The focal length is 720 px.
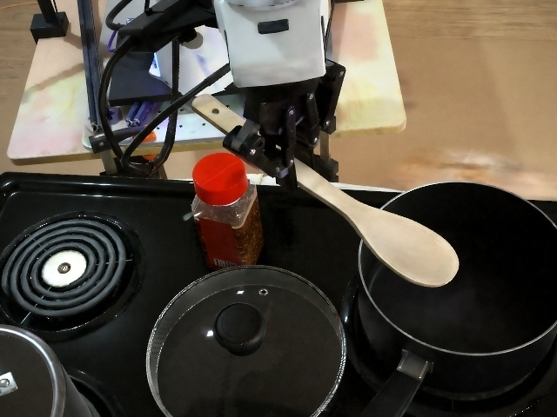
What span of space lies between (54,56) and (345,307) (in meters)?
0.891

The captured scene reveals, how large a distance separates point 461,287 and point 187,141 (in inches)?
23.53

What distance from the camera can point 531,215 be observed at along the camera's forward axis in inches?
29.09

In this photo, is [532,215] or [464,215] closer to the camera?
[532,215]

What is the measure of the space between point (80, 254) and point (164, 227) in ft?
0.346

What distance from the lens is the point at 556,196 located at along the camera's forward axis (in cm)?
200.7

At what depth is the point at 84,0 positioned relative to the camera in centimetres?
145.5

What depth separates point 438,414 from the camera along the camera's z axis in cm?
70.7

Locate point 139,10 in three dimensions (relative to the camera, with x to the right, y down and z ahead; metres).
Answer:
(-0.278, -0.397, 1.449)

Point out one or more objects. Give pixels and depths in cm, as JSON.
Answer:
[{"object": "dark grey saucepan", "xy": [77, 403], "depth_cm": 65.2}, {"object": "wooden spoon", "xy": [390, 246], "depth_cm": 63.0}]

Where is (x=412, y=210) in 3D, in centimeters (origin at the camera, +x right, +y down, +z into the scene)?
(14.5, 0.2, 78.4)

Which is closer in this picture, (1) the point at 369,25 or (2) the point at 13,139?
(2) the point at 13,139

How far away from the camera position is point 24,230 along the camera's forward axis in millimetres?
905

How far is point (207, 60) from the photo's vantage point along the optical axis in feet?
3.902

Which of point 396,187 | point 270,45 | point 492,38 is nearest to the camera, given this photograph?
point 270,45

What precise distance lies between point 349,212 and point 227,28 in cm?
22.5

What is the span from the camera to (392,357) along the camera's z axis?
2.306 ft

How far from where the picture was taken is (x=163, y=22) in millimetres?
551
